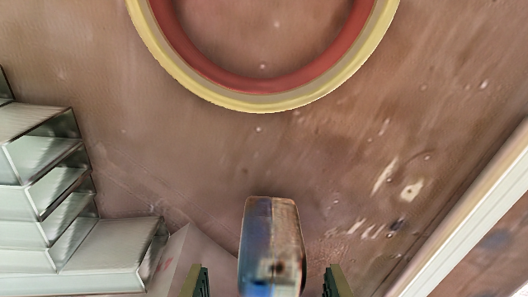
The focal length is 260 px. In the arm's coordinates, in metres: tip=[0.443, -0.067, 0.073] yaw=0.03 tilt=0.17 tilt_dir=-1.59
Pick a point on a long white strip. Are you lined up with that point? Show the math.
Long white strip: pixel (492, 186)
Going straight down, the gripper lands at: (265, 209)
Gap right in the picture ≈ 0.122 m
Gap up in the picture ≈ 0.026 m
Picture right, in the arm's axes = (cos(yaw), sin(yaw)) = (cos(0.03), sin(0.03)) = (1.000, 0.030)
Picture up, in the arm's axes = (-sin(yaw), cos(yaw)) = (-0.030, 1.000)
Move = gap right × picture right + gap up × picture up = 0.122 × (1.000, 0.030) + 0.026 × (-0.030, 1.000) = (0.121, 0.030) m
New position = tip + move = (0.443, -0.067) + (0.121, 0.030) = (0.564, -0.037) m
Distance to move = √(0.121² + 0.030²) = 0.125 m
Lined up (within 0.02 m)? 0.125 ≥ 0.02, so no
